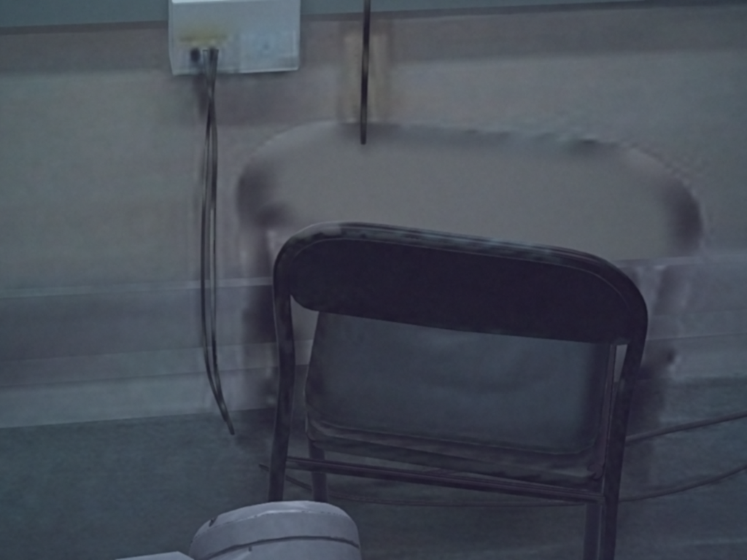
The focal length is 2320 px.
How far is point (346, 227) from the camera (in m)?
2.649
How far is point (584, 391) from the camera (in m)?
2.901
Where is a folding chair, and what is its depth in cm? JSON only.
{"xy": [491, 380], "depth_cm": 291.5}
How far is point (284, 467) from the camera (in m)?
2.897
